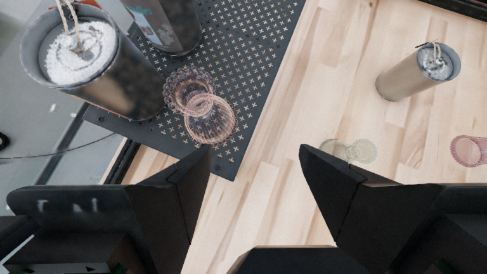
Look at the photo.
How far is it, along the gripper's heading, from the fingertips to the pink glass candlestick holder @ (194,87) (m)? Round it. Format: JSON
Answer: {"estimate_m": 0.05}
Is the fingertip distance to point (290,124) shorter than 0.2 metres? Format: JSON
Answer: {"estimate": false}
Is the metal can @ (112,92) leftward or rightward of the gripper? Format: JSON
Answer: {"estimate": "left"}
Check: point (392,125) lies to the left of the end effector? Format: JSON
Answer: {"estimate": false}
Which lies nearer to the arm's fingertips, the black metal rack @ (222,171) or point (305,143)? Format: JSON
Answer: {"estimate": "black metal rack @ (222,171)"}
distance left right from fingers to the pink glass candlestick holder @ (194,87) (m)? Round it. Format: JSON Count right as positive.
Answer: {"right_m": -0.05}
i need the depth for the metal can @ (112,92)
In m, please. Round it. Format: JSON
Answer: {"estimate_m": 0.14}
What forward advance puts the fingertips level with point (392,125) (m)? Round it. Format: JSON
Answer: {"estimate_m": 0.23}
